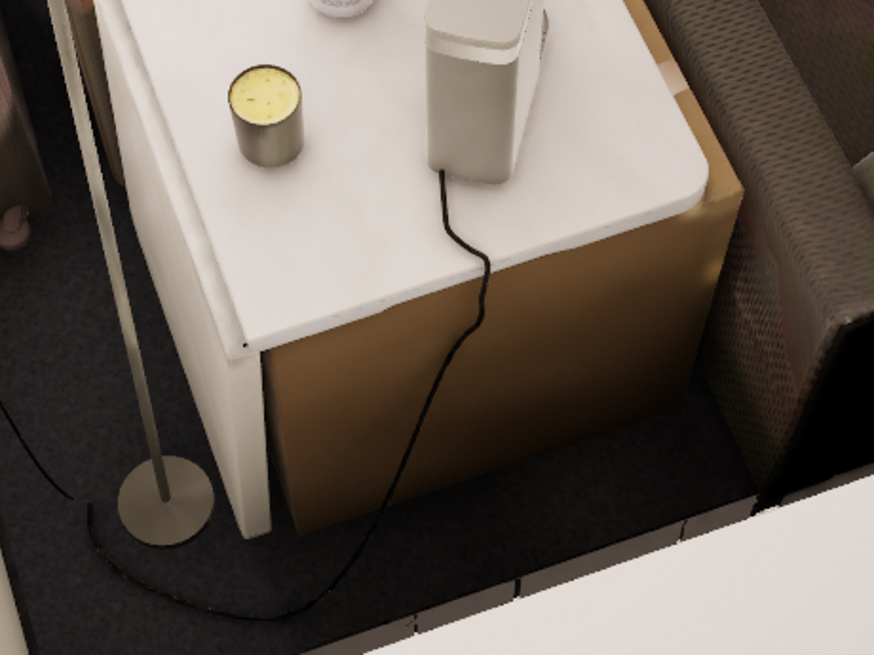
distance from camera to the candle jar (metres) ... 2.2
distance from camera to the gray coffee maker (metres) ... 2.2
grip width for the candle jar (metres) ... 0.1
